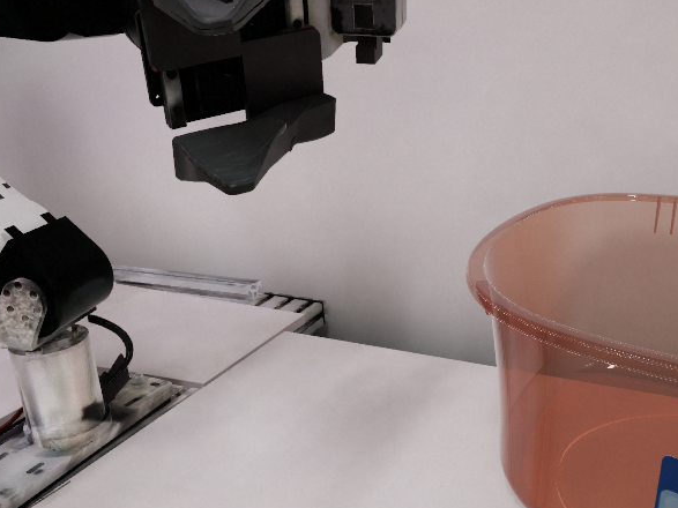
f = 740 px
Would point (250, 16) be more than 80 centimeters from the camera in this shot?
No
which is deeper point (283, 433) or point (128, 330)
Point (128, 330)
How far is point (252, 326) from me, looking through this camera?
83.6 centimeters
What's the depth to point (268, 94)?
42.9 centimeters
